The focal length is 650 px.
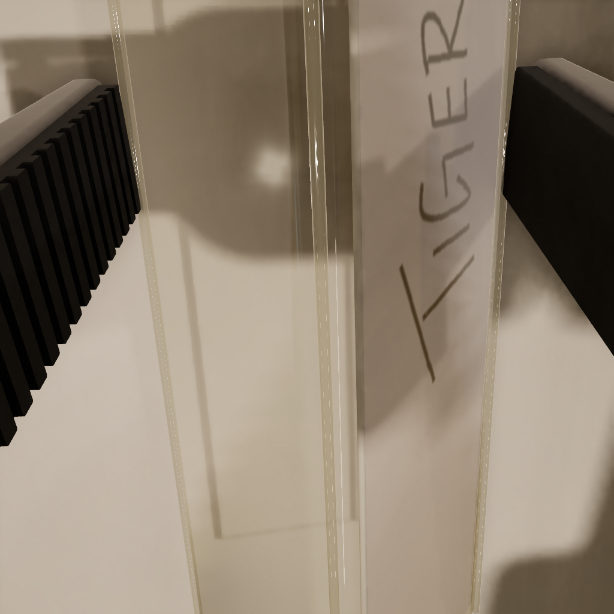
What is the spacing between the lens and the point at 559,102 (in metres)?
0.081

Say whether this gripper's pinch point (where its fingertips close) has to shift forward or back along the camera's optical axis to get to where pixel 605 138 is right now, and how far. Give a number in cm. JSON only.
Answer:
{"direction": "back", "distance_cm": 4.1}

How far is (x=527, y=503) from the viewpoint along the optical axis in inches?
6.21

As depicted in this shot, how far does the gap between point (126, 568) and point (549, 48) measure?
15.4 centimetres

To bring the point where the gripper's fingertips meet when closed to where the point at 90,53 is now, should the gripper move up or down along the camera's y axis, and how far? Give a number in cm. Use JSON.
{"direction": "up", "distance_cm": 1.8}

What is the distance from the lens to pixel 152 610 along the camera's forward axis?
0.171 metres

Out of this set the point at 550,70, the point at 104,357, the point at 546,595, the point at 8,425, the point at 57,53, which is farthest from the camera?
the point at 546,595

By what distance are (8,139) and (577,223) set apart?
0.066m

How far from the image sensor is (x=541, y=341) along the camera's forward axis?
14.3 cm

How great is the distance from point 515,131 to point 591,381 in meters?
0.072

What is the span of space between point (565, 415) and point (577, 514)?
2.8cm

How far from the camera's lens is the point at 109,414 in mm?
150

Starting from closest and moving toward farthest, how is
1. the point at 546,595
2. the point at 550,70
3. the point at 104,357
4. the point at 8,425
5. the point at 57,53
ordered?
the point at 8,425 < the point at 550,70 < the point at 57,53 < the point at 104,357 < the point at 546,595

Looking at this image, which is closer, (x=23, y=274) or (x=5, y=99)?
(x=23, y=274)

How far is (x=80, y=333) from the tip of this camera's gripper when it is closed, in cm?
7.1

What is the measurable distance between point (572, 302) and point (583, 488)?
0.048 m

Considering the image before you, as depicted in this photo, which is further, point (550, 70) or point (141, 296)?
point (141, 296)

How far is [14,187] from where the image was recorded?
0.065m

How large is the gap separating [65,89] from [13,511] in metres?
0.112

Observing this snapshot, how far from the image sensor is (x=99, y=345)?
144 millimetres

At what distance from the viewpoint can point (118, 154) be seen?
0.320ft

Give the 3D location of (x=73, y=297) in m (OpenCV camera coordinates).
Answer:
(-0.028, -0.001, 0.078)

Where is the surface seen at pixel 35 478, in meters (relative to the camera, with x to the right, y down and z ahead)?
(-0.066, 0.041, 0.157)

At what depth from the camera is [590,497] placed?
157 mm

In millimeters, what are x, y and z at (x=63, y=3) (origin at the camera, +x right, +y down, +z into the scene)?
(-45, -56, 120)

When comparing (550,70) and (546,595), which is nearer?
(550,70)

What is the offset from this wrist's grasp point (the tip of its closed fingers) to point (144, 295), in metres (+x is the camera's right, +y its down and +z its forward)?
(-0.037, 0.027, 0.031)
